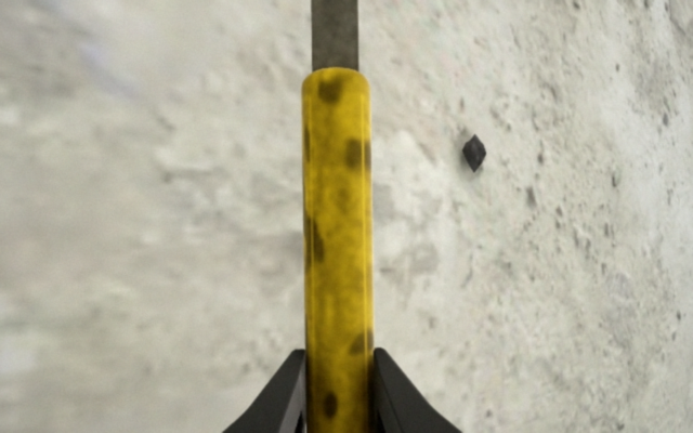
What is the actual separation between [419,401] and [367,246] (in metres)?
0.04

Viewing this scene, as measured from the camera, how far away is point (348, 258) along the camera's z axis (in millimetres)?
99

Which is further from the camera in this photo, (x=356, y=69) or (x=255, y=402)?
(x=356, y=69)

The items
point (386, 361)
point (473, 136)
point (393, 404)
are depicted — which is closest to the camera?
point (393, 404)

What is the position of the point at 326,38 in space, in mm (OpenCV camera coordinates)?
(-5, -45, 105)

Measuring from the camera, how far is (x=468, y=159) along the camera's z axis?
227mm

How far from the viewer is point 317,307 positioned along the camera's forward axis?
10.0 cm

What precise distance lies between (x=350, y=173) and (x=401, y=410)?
5.2cm

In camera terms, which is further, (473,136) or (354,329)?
(473,136)

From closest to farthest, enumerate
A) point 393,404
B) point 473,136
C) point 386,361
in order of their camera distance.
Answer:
point 393,404 → point 386,361 → point 473,136

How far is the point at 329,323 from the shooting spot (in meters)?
0.10

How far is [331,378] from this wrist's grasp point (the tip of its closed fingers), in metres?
0.01

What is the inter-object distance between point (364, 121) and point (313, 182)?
19mm

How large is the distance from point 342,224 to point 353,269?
0.43 inches

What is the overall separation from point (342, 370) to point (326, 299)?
0.057 ft

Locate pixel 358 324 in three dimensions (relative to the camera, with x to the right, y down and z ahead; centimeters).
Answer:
(0.3, 2.6, 10.0)

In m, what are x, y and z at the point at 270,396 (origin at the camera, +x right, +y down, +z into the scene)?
(-0.015, 0.035, 0.080)

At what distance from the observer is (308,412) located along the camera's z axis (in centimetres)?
10.4

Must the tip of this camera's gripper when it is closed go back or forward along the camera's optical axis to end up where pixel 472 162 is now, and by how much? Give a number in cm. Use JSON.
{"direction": "forward", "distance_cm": 11.7}

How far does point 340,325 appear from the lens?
9.9 cm

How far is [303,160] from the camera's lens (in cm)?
10.4

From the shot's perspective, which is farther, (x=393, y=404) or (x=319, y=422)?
(x=319, y=422)

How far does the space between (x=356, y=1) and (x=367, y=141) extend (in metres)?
0.04

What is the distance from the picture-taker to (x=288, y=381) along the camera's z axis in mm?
87

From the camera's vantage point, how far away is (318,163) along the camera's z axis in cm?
10.0

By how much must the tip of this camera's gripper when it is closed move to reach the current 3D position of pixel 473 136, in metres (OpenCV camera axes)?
(0.072, -0.084, 0.118)
